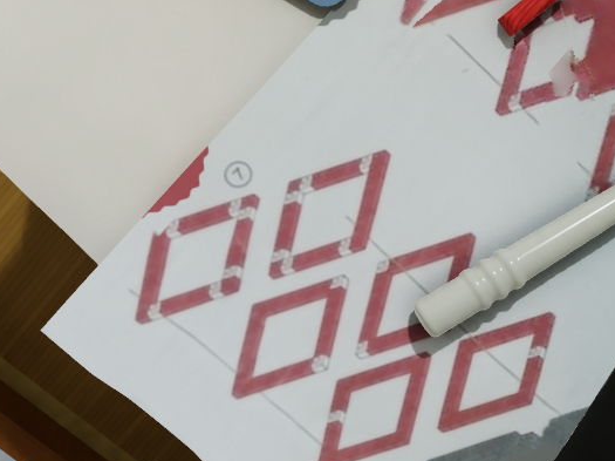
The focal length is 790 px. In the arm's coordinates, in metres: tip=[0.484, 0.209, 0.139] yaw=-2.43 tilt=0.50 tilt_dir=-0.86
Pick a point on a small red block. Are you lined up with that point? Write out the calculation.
Small red block: at (508, 21)
Going straight down, the gripper lands at: (248, 304)
Offset right in the picture: about 0.090 m
Offset up in the picture: about 0.100 m
Picture right, in the arm's axes = (cos(yaw), sin(yaw)) = (cos(-2.43), sin(-2.43)) = (-0.757, -0.653)
Picture up, in the arm's axes = (-sin(yaw), cos(yaw)) = (0.653, -0.757)
Move = offset right * picture right + offset up * picture up = 0.090 * (-0.757, -0.653) + 0.100 * (0.653, -0.757) = (-0.003, -0.134) m
Goal = tip + move = (0.484, 0.209) + (-0.003, -0.134) = (0.481, 0.075) m
Distance to move = sqrt((-0.003)^2 + (-0.134)^2) = 0.134 m
Lined up (within 0.02 m)? 0.134 >= 0.02, so no
